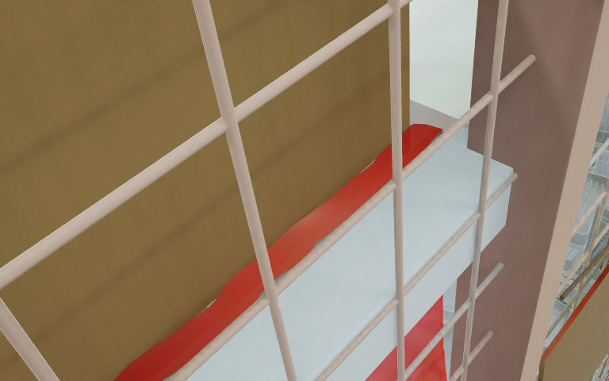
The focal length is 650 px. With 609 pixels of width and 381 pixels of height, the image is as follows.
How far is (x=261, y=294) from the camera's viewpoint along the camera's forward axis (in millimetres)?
294

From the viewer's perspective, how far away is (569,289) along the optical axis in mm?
398

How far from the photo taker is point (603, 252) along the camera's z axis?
1.473 feet
